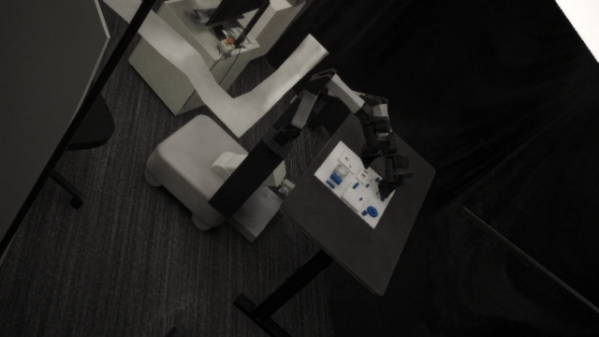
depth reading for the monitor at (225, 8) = 12 ft
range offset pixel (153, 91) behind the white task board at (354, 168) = 2 ft
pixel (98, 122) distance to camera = 10 ft
